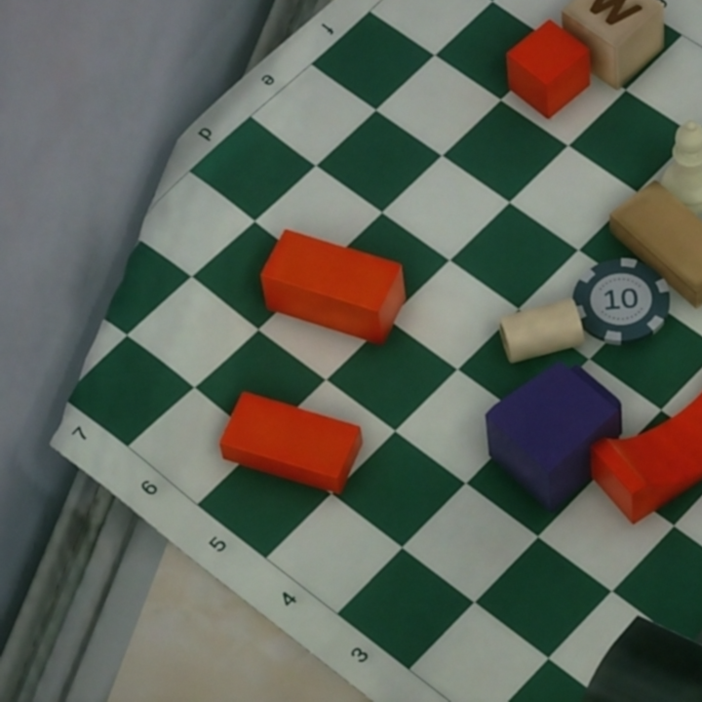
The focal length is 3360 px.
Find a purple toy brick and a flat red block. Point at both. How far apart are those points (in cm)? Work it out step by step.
Purple toy brick: at (559, 421), depth ≈ 129.5 cm
Flat red block: at (268, 421), depth ≈ 132.3 cm
Offset across the image ≈ 11.4 cm
Depth offset = 132.3 - 129.5 = 2.8 cm
Straight-line distance = √(offset across the image² + depth offset²) = √(11.4² + 2.8²) = 11.7 cm
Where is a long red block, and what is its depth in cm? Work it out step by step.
Location: (307, 291)
Edges: (265, 265), (401, 308)
Size in the image = √((401 - 265)² + (308 - 265)²) = 143 px
Actual size ≈ 5.8 cm
Distance from the camera = focal length · actual size / size in the image = 3360 · 5.8 / 143 = 136.3 cm
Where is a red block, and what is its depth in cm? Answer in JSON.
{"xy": [634, 469], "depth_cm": 129.2}
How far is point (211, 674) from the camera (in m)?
1.281
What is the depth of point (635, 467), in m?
1.296
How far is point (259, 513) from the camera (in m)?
1.316
